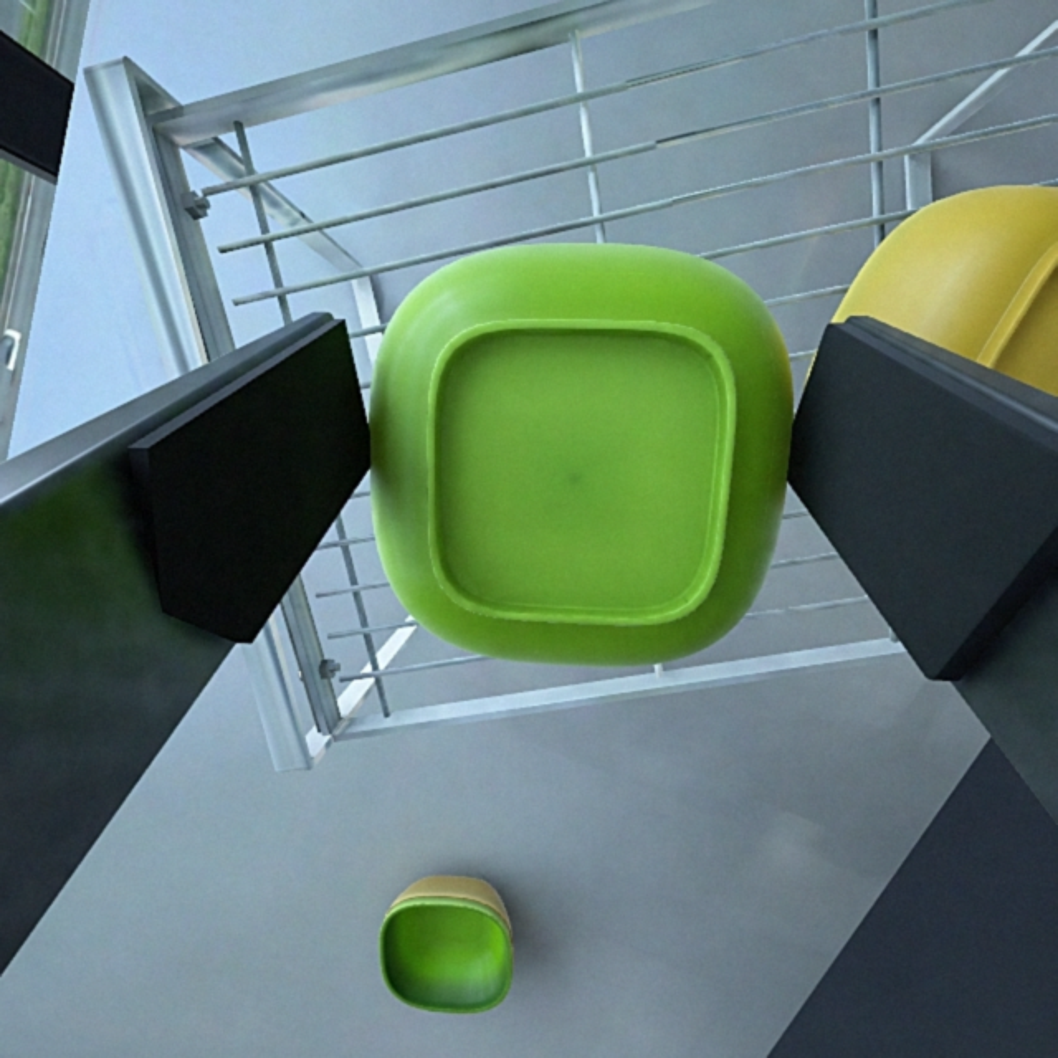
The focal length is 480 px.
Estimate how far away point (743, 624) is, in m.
0.323
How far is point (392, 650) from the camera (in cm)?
24.5
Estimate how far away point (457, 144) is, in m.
0.279
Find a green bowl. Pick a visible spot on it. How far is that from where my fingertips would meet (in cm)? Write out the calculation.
Where the fingertips would meet: pixel (577, 397), depth ≈ 9.2 cm
Green bowl: pixel (505, 478), depth ≈ 8.1 cm
Ahead = object depth - fingertip depth = 8.1 - 9.2 = -1.1 cm
Right of the fingertips ≈ -1.3 cm
Down from the fingertips ≈ 1.7 cm
Distance = √(ahead² + right² + down²) = √((-1.1)² + (-1.3)² + 1.7²) = 2.4 cm
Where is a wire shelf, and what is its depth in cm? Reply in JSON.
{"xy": [166, 225], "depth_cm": 13.1}
